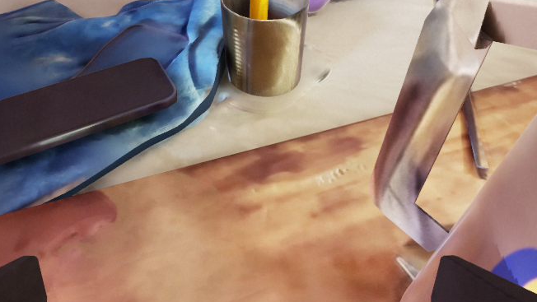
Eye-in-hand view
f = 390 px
How long is a straight line from the fingertips to the tin can near <277, 53>?
Roughly 292mm.
What's the z-distance of the yellow screwdriver near <262, 3> from the camera?
Depth: 383mm.
To center the yellow screwdriver near <262, 3> on the gripper's axis, what sideways and vertical motion is required?
Just 26mm to the right and 32mm up.
Are my fingertips within 400mm of the black phone near <7, 130>?
yep
How far would my fingertips travel in a straight line to get to the surface at <207, 230>?
179mm from the fingertips.
